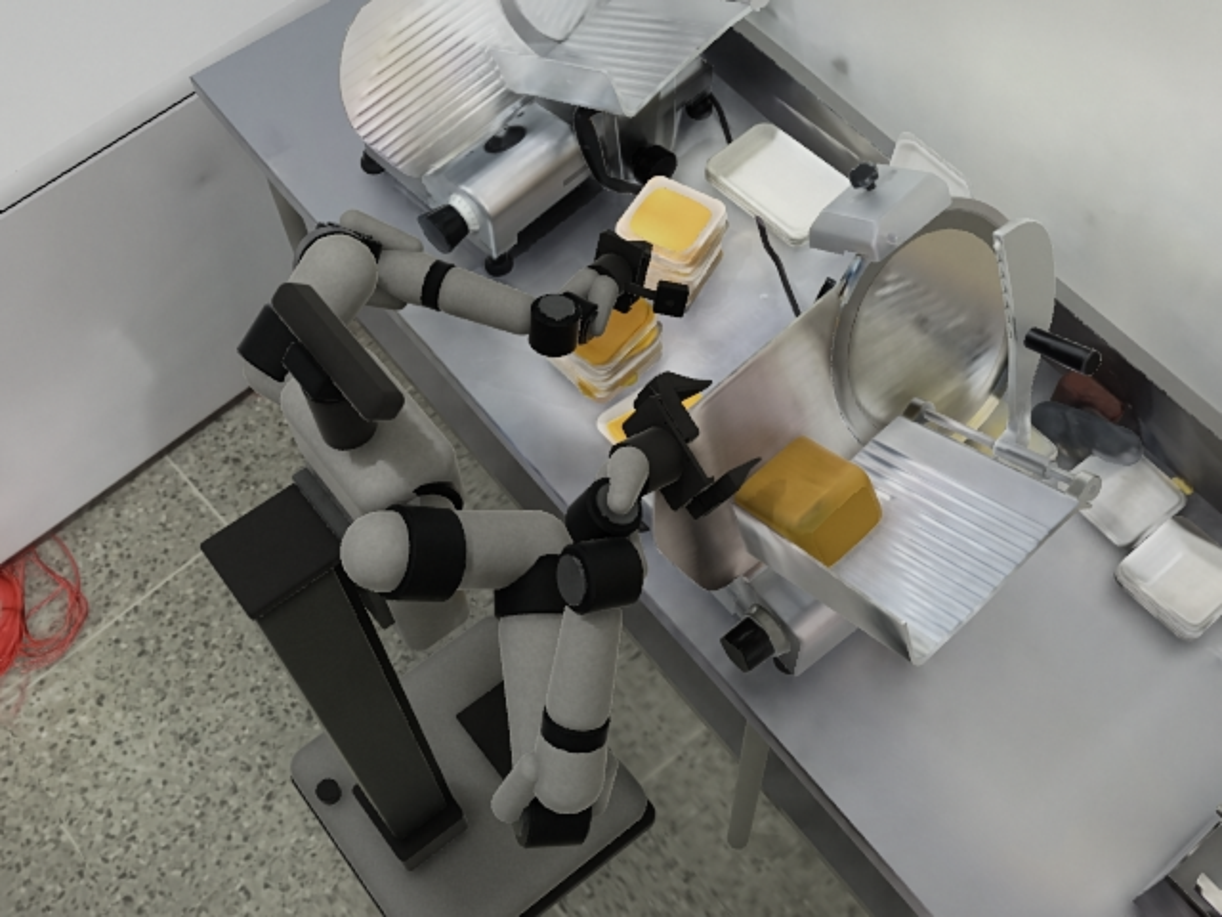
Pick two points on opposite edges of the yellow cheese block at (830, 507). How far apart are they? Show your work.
Actual size: about 13.9 cm
Edge pixels: (767, 463), (868, 534)
Apparent size = sqrt((868 - 767)^2 + (534 - 463)^2) = 123 px
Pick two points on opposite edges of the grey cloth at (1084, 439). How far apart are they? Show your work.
Actual size: about 6.3 cm
Edge pixels: (1077, 458), (1094, 415)
Apparent size = sqrt((1094 - 1077)^2 + (458 - 415)^2) = 46 px
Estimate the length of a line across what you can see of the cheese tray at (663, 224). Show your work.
Actual size: about 12.4 cm
Edge pixels: (634, 199), (707, 238)
Apparent size = sqrt((707 - 634)^2 + (238 - 199)^2) = 83 px
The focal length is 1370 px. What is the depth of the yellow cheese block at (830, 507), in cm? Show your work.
Depth = focal length * actual size / apparent size = 1370 * 13.9 / 123 = 154.8 cm
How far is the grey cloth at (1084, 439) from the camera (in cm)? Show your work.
Depth = focal length * actual size / apparent size = 1370 * 6.3 / 46 = 187.6 cm
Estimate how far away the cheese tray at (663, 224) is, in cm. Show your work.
Depth = focal length * actual size / apparent size = 1370 * 12.4 / 83 = 204.7 cm
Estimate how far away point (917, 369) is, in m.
1.664
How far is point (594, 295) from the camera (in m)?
1.779
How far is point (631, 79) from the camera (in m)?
1.851
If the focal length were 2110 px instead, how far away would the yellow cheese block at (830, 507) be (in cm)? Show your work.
Depth = focal length * actual size / apparent size = 2110 * 13.9 / 123 = 238.4 cm
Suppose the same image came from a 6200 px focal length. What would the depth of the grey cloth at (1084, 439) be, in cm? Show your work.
Depth = focal length * actual size / apparent size = 6200 * 6.3 / 46 = 849.1 cm
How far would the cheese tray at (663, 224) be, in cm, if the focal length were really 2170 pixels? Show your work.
Depth = focal length * actual size / apparent size = 2170 * 12.4 / 83 = 324.2 cm
